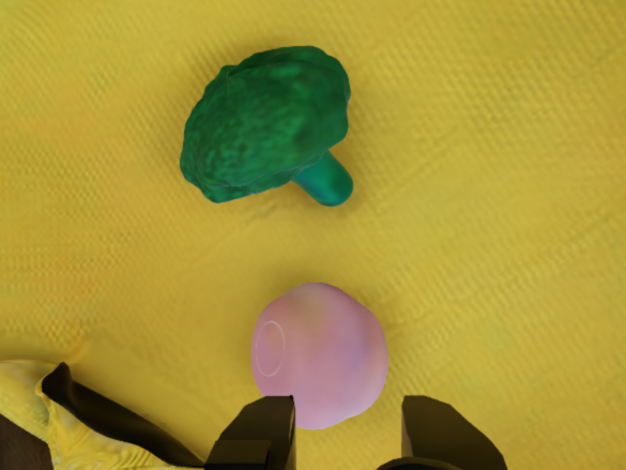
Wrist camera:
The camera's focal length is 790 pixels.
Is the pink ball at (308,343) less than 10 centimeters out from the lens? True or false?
False
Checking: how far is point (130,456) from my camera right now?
Roughly 24.5 centimeters
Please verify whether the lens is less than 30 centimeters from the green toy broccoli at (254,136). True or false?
True
